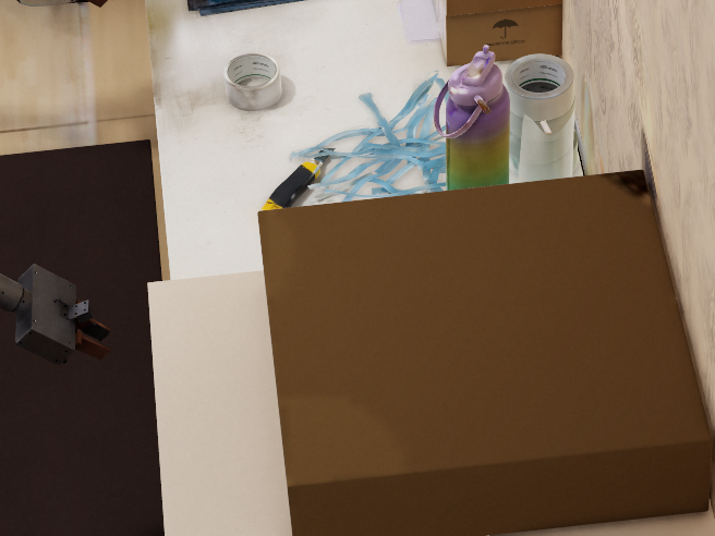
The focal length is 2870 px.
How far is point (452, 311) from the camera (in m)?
3.68
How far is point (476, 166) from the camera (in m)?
4.31
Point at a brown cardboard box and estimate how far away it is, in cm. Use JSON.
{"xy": [535, 396], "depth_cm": 356.2}
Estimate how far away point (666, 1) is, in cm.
353.4
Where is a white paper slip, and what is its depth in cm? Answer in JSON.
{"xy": [421, 21], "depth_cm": 475.2}
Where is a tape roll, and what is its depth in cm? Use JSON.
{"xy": [560, 102], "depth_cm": 433.5}
